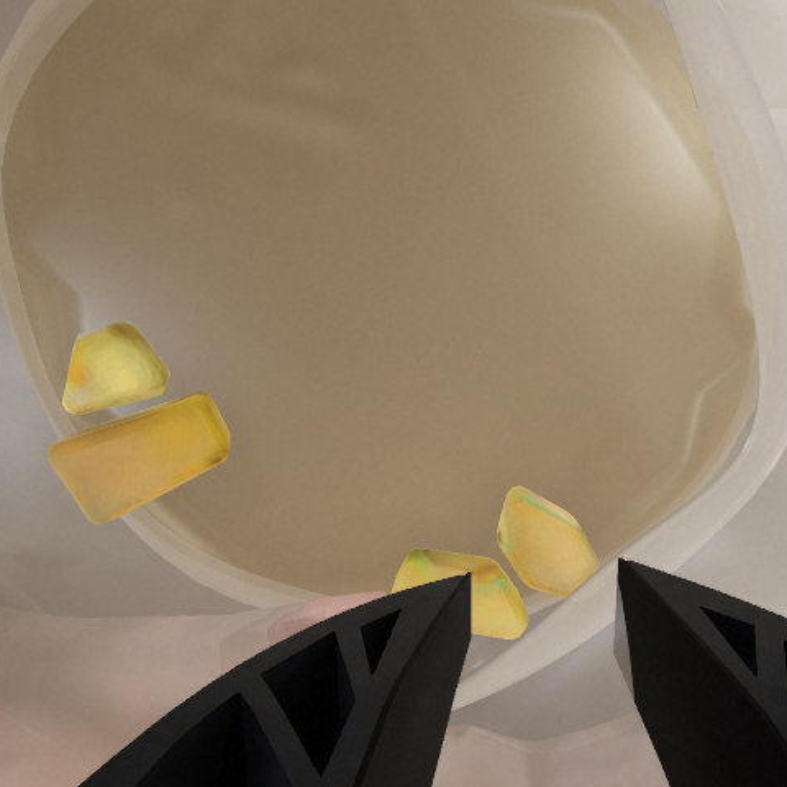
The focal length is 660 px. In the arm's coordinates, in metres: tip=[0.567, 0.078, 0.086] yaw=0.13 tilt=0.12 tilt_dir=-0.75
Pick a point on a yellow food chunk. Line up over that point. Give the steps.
Yellow food chunk: pixel (566, 548)
Going straight down, the gripper lands at: (519, 515)
Error right in the image ~ 0.009 m
Error up in the image ~ -0.007 m
Image right, in the arm's axes = (cos(yaw), sin(yaw)) = (cos(0.13), sin(0.13)) = (0.992, 0.130)
Image up, in the arm's axes = (-sin(yaw), cos(yaw)) = (-0.130, 0.992)
Move = error right * image right + error up * image up = 0.009 * (0.992, 0.130) + (-0.007) * (-0.130, 0.992) = (0.010, -0.006) m
Target = tip + move = (0.567, 0.078) + (0.010, -0.006) = (0.577, 0.072) m
Length of the move = sqrt(0.010**2 + (-0.006)**2) = 0.012 m
Already lined up (within 0.02 m)? 0.012 < 0.02, so yes
